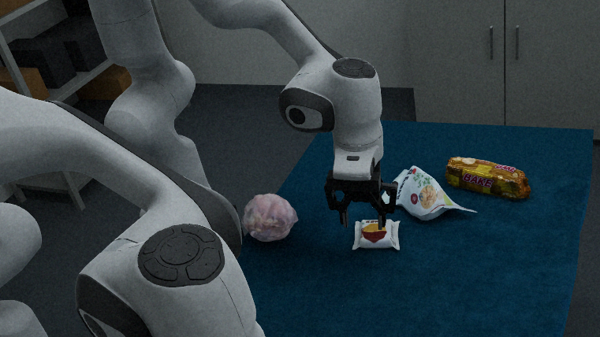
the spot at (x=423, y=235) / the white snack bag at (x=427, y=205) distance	0.07 meters.
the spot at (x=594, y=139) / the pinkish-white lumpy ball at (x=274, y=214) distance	1.90 meters.
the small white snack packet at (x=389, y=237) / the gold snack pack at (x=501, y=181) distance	0.27 meters.
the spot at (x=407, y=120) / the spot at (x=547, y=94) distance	0.73 meters.
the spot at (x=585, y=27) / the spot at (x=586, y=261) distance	0.90 meters.
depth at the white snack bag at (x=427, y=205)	1.29 meters.
